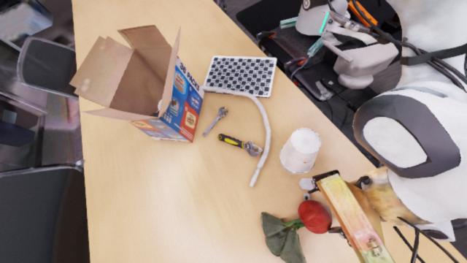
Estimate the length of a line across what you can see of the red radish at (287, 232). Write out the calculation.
True span ≈ 17.4 cm
Edges: (273, 254), (310, 199)
Apparent span = √((310 − 273)² + (254 − 199)²) = 66 px
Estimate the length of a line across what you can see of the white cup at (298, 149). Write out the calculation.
True span ≈ 8.1 cm
Edges: (283, 145), (316, 155)
Apparent span = √((316 − 283)² + (155 − 145)²) = 34 px
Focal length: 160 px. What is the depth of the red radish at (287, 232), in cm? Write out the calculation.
Depth = focal length × true span / apparent span = 160 × 17.4 / 66 = 42.2 cm
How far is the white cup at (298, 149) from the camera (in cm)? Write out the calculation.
Depth = focal length × true span / apparent span = 160 × 8.1 / 34 = 38.1 cm
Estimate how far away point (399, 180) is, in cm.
22.5
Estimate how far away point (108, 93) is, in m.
0.462
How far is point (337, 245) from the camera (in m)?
0.426
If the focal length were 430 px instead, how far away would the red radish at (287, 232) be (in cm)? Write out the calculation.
Depth = focal length × true span / apparent span = 430 × 17.4 / 66 = 113.4 cm
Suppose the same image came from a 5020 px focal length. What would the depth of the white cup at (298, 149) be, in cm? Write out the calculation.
Depth = focal length × true span / apparent span = 5020 × 8.1 / 34 = 1195.9 cm
